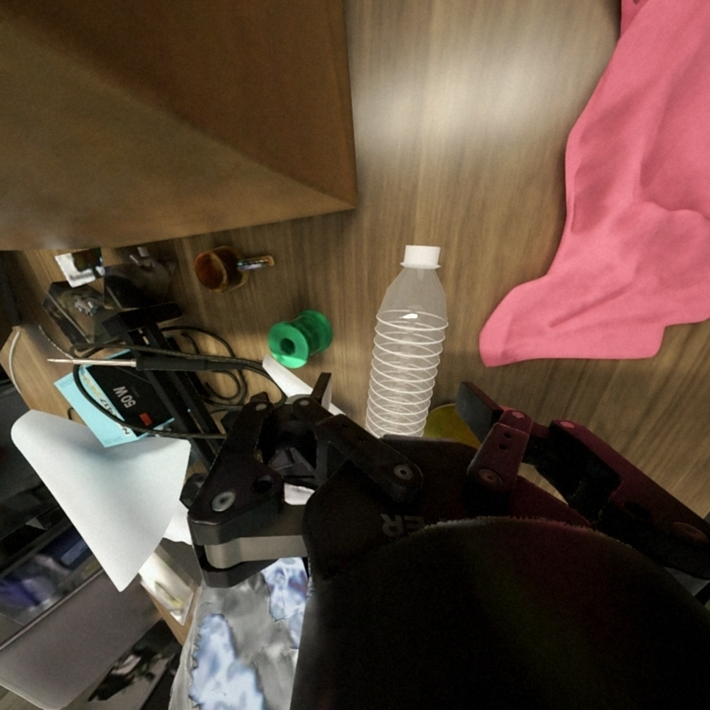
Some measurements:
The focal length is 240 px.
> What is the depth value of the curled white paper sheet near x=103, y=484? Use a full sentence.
Looking through the camera, the curled white paper sheet near x=103, y=484 is about 300 millimeters away.
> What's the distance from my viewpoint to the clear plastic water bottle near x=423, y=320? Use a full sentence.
Looking through the camera, the clear plastic water bottle near x=423, y=320 is about 186 millimeters away.
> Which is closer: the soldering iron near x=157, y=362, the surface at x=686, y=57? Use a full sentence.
In the comparison between the soldering iron near x=157, y=362 and the surface at x=686, y=57, the closer to the camera is the surface at x=686, y=57.
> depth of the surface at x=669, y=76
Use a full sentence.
From the lens, the surface at x=669, y=76 is about 128 millimeters away.
